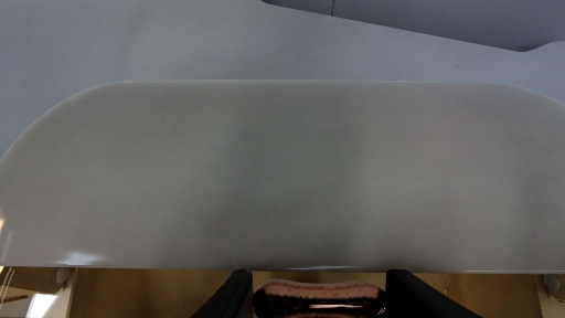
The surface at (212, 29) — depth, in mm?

About 466 mm

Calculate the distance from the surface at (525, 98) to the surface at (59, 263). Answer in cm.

About 20.3 cm

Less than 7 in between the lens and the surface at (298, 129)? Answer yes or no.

Yes

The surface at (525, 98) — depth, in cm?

About 16.2 cm

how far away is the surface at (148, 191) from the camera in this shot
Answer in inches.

About 5.0 in

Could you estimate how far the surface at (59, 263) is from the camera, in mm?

About 119 mm

